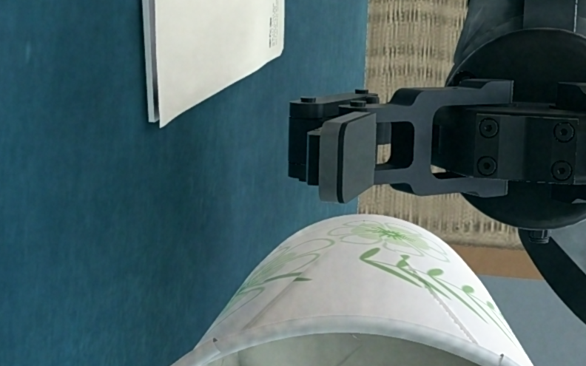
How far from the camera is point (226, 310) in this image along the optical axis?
15.7 centimetres

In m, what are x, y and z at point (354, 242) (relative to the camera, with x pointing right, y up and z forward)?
(0.011, -0.010, 0.169)

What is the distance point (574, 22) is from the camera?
381mm

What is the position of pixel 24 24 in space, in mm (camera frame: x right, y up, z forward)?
(-107, 63, 391)

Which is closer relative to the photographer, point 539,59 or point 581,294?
point 539,59

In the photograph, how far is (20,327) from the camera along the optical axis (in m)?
0.408

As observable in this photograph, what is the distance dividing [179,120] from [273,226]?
0.660ft

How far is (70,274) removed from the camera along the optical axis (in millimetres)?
444

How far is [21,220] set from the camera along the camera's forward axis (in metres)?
0.402

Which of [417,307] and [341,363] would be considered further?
[341,363]

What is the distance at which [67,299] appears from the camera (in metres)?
0.444

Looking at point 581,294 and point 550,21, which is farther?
point 581,294

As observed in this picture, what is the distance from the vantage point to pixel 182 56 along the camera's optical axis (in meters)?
0.520

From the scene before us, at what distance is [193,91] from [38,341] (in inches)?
6.91

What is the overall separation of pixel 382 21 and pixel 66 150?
79.8 cm

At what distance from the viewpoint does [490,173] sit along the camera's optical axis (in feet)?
1.005

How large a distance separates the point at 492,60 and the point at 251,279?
0.208 m
